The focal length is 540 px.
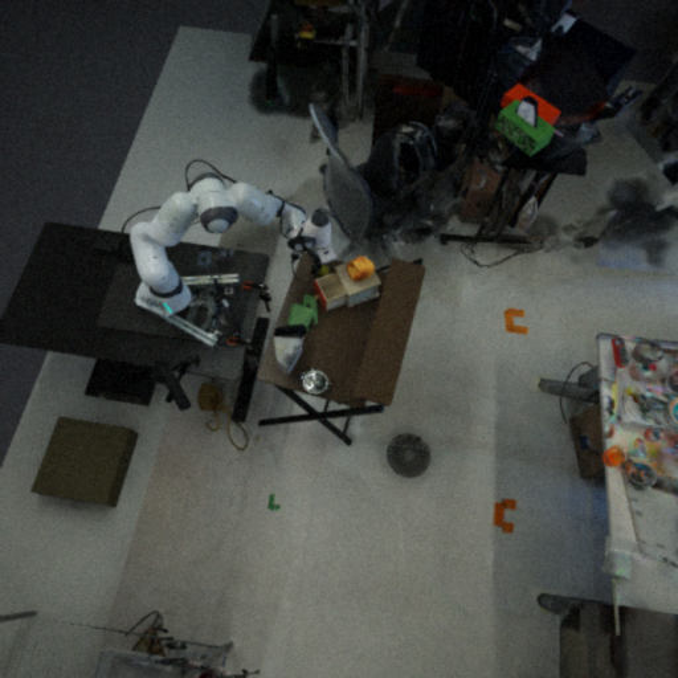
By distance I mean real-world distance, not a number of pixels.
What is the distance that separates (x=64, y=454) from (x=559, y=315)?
8.978 ft

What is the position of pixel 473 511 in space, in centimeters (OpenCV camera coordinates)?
(66.3, 85.3, 266.9)

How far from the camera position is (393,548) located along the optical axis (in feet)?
8.51

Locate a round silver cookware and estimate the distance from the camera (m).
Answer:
(313, 379), 2.146 m

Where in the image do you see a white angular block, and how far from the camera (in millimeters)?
(285, 348), 2095 millimeters

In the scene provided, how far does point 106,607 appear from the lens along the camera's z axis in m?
2.48

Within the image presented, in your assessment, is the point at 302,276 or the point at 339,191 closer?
the point at 302,276

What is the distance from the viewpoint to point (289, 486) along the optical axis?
2704mm

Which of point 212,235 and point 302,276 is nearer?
point 302,276

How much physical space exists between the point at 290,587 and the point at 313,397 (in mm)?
925

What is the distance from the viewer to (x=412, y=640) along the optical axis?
2.44 meters

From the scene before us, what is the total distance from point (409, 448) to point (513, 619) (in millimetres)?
897

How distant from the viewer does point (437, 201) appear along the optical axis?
3.42 metres

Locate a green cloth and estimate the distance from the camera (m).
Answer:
[307,318], 2.268 m

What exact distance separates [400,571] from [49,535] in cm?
168.8

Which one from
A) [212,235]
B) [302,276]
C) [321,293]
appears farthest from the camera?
[212,235]

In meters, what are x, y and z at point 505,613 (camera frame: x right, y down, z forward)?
(0.765, 1.265, 2.490)

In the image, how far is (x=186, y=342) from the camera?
7.327ft

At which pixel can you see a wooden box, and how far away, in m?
[350,294], 2.220 m

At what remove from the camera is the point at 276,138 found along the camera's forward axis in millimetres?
3612

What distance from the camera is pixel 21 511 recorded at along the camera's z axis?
8.655 ft
